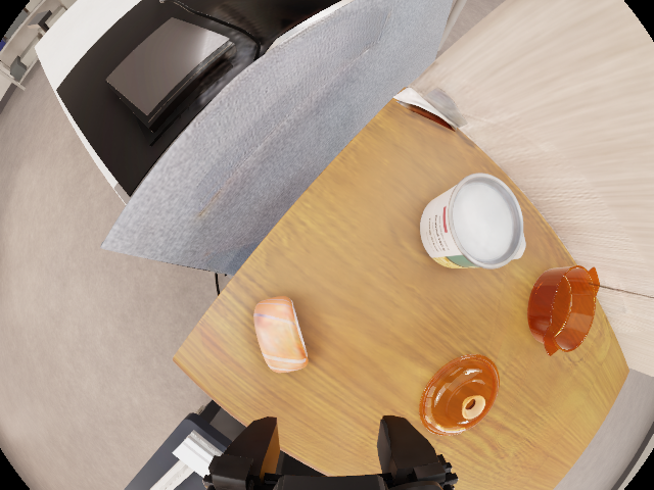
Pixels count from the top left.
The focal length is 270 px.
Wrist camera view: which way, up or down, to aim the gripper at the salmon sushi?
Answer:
up
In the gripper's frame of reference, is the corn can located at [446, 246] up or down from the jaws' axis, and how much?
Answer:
up by 0.09 m
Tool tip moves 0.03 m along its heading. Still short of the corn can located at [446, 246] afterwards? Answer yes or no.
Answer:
yes
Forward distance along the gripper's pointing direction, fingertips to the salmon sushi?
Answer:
0.06 m
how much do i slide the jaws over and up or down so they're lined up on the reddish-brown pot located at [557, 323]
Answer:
right by 0.25 m; up by 0.01 m
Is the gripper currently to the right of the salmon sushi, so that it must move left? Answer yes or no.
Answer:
yes
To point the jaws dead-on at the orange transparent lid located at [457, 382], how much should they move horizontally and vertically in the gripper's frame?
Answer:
right by 0.11 m; down by 0.02 m
